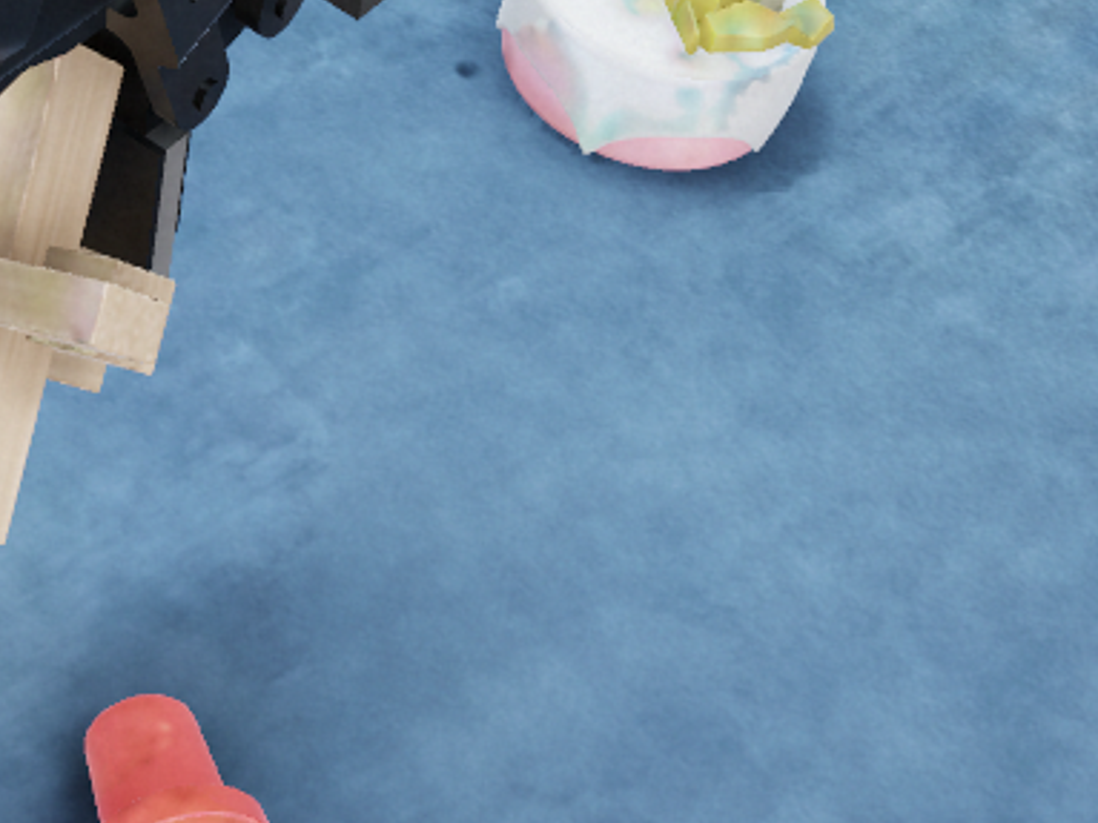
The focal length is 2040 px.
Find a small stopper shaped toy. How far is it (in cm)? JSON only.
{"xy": [141, 764], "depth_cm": 32.8}
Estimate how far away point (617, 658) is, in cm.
38.5
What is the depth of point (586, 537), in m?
0.399
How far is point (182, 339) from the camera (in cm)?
40.7
